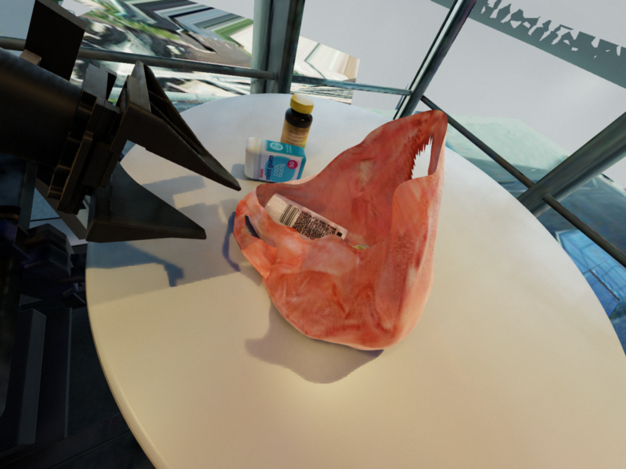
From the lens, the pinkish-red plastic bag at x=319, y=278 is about 22 centimetres away.
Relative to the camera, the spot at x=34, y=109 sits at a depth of 13 centimetres.
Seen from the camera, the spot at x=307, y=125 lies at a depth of 42 centimetres.
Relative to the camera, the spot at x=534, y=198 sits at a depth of 105 centimetres.
